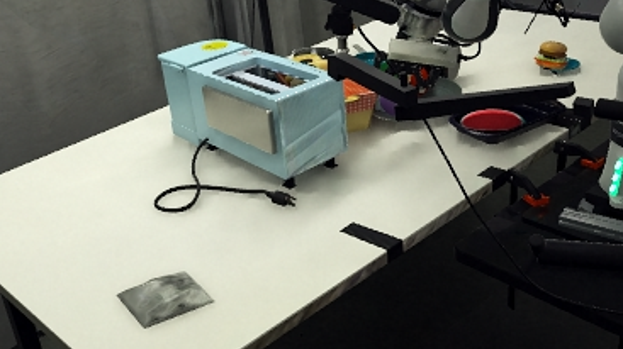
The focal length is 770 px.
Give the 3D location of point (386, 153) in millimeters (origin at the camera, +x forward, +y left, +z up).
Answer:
(1693, -161, 46)

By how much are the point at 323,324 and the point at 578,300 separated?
1231mm

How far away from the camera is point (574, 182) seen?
1592 mm

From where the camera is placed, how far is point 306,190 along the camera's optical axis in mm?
1572

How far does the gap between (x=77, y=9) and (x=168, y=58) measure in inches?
25.82

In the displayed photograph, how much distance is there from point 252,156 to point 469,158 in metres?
0.46

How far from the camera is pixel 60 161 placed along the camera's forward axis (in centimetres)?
179.7

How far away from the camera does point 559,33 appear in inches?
90.16

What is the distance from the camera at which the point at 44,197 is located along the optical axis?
1.64 m

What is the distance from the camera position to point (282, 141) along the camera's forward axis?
1514mm

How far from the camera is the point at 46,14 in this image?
2170 mm

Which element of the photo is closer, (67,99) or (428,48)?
(428,48)

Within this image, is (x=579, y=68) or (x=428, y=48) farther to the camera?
(x=579, y=68)

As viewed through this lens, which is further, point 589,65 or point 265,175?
point 589,65

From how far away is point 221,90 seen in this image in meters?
1.61

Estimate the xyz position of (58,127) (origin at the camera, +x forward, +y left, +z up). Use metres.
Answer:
(2.296, 0.777, 0.143)

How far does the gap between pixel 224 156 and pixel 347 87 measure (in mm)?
384

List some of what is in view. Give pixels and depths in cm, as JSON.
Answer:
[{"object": "light blue toaster oven", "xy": [228, 88], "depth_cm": 159.0}, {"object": "small grey packet", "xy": [158, 292], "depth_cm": 126.6}]
